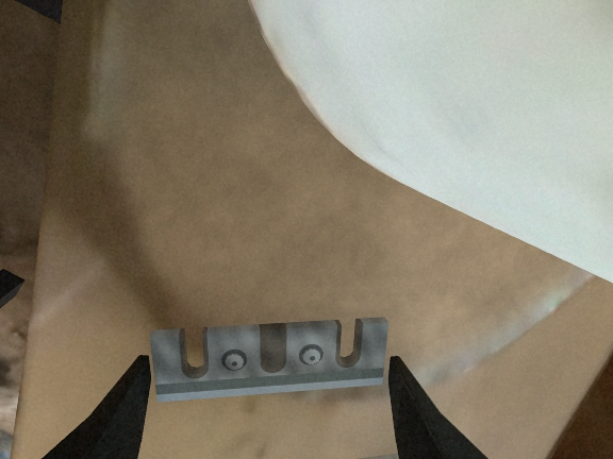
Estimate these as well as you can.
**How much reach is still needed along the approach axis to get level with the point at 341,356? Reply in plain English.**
Looking down the gripper's axis, the fingertips are behind the point at 341,356 by 0.8 cm.

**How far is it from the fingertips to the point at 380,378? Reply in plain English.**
The Euclidean distance from the gripper fingertips to the point at 380,378 is 4.3 cm.

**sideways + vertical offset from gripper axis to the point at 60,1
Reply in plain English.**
The sideways and vertical offset from the gripper's axis to the point at 60,1 is 20.0 cm to the left and 19.1 cm up.

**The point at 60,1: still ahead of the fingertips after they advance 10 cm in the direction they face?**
Yes.

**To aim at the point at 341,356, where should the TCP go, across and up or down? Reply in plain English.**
To center the point at 341,356 on the tool axis, the gripper moves 2.7 cm to the right and 0.7 cm up.

